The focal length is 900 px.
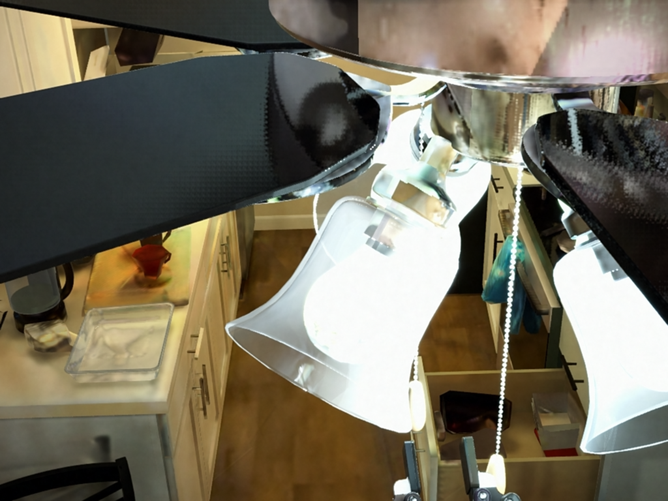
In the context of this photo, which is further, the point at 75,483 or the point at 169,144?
the point at 75,483

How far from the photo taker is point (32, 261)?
35.3cm

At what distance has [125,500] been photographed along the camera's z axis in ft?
6.968

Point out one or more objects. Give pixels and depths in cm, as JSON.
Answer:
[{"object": "chair", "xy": [50, 477], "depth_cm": 209.3}]

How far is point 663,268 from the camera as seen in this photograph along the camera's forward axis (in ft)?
0.928

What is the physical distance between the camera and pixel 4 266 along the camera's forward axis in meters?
0.350

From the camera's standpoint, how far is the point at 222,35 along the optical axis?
0.613m

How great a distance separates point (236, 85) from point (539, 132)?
0.546 feet

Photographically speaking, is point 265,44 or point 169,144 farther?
point 265,44

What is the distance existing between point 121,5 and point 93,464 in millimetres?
1611

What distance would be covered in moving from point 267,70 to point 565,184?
0.664 feet

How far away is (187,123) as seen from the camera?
433 mm

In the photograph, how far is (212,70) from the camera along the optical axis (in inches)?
18.60

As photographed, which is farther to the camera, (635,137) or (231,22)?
(231,22)

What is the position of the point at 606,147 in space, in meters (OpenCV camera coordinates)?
(0.113, -0.043, 0.372)

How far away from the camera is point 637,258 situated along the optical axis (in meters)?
0.286

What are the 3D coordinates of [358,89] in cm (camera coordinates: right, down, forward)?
(1.3, -8.4, 46.4)

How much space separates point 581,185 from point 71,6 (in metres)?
0.546
